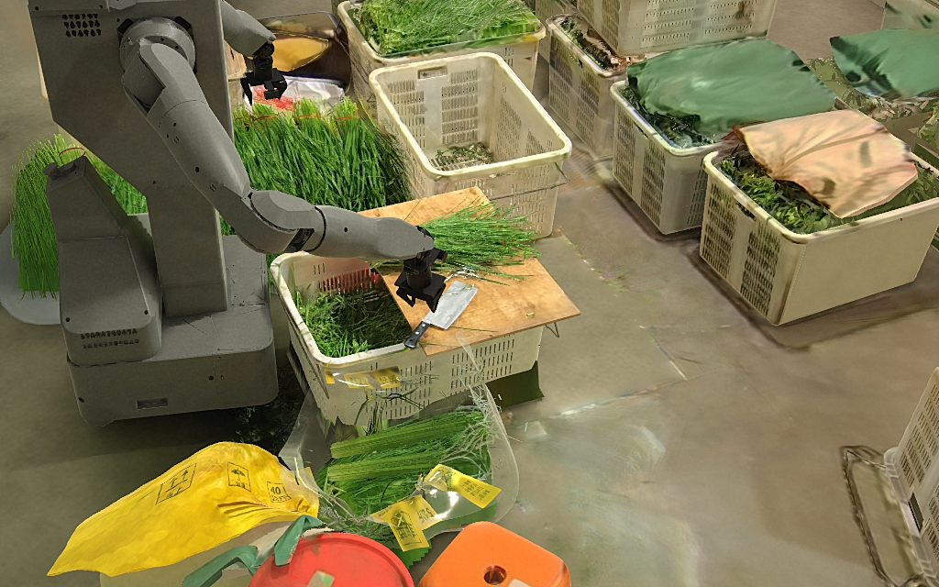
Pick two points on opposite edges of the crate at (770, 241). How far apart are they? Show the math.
Real size ≈ 58.2 cm
Edges: (806, 115), (831, 307)
Size in the image = √((831 - 806)² + (307 - 115)²) = 194 px
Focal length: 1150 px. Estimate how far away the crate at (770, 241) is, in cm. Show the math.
Depth = focal length × real size / size in the image = 1150 × 58.2 / 194 = 345.0 cm
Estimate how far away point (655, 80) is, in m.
3.72
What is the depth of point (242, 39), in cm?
337.8
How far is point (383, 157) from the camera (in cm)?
360.2
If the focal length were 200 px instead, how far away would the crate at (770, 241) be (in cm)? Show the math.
Depth = focal length × real size / size in the image = 200 × 58.2 / 194 = 60.0 cm
